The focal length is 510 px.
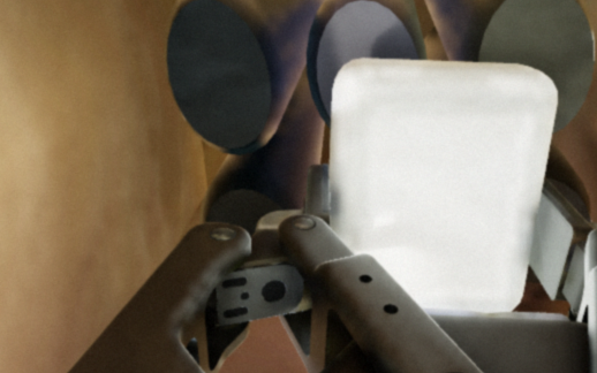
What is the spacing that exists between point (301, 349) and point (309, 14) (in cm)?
20.4

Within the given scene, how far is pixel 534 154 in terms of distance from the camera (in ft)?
0.438

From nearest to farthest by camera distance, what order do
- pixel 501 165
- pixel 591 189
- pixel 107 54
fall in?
pixel 501 165, pixel 107 54, pixel 591 189

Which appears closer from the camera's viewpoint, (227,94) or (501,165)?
(501,165)

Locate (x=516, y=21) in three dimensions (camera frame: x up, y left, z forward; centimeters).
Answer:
(5.3, -7.0, 16.0)

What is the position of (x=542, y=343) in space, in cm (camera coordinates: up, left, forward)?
(-2.7, -4.2, 8.8)

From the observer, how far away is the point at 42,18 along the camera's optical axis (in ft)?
0.472

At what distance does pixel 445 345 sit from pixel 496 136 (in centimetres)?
7.3

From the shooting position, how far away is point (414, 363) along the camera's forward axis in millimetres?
74

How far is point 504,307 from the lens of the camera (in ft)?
0.492

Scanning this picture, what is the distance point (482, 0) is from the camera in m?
0.165

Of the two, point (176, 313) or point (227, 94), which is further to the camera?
point (227, 94)

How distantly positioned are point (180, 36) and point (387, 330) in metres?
0.128

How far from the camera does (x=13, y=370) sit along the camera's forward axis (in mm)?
124

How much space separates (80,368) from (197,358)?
0.026 metres

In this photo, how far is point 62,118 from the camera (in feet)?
0.489

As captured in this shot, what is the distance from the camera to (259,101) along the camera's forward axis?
0.181 metres

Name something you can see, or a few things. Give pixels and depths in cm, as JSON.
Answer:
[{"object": "dark cylinder", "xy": [248, 58], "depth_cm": 17.4}]
